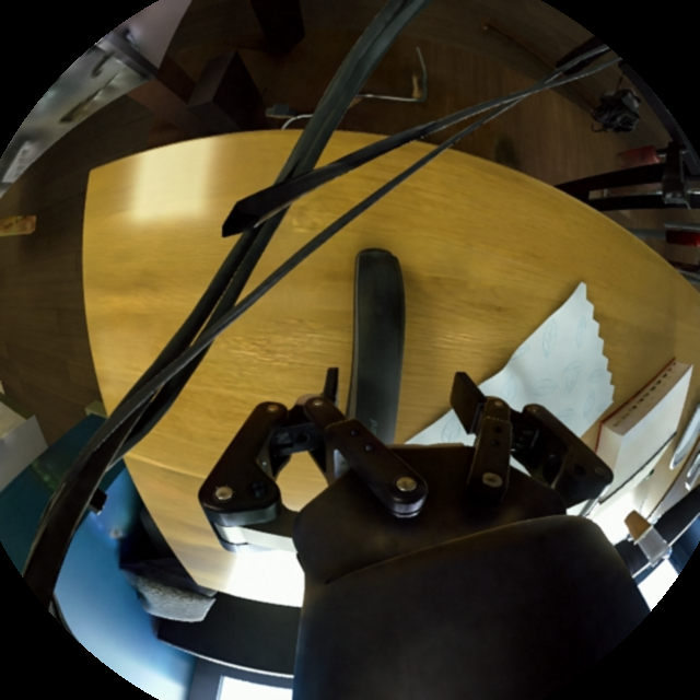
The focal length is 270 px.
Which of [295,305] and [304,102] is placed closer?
[295,305]

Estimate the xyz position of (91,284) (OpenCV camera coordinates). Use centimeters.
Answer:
(-26.4, -6.6, 18.7)

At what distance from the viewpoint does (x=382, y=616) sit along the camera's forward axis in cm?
2.5

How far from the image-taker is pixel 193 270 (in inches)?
7.48

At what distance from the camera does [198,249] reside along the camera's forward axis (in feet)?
0.61

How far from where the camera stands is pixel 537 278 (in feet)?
0.64

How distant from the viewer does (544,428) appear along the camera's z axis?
0.10 metres

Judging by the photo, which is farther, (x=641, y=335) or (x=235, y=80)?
(x=235, y=80)

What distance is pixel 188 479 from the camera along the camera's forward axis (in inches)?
10.39

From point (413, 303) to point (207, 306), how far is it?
16.1cm

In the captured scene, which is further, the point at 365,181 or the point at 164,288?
the point at 164,288

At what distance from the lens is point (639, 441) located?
21.6cm

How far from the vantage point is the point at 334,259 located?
0.19 meters

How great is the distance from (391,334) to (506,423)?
0.270 feet

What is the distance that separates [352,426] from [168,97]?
2.772 ft

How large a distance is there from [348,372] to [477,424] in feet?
0.39

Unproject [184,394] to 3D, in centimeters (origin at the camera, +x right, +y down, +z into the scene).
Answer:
(-15.7, 4.2, 22.6)
